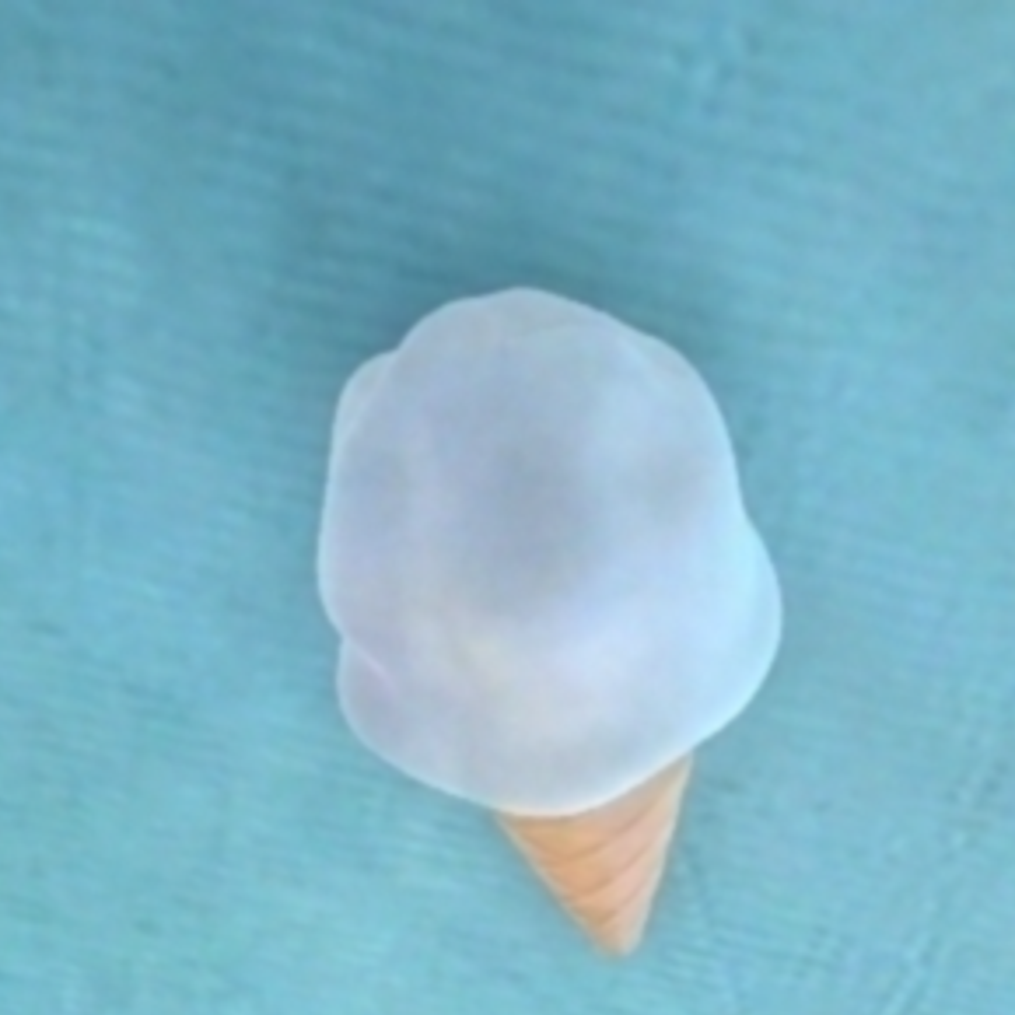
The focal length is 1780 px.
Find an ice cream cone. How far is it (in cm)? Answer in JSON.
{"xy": [558, 460], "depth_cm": 14.0}
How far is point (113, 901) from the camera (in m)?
0.22
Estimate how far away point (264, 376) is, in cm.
18.0
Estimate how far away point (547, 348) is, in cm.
14.3
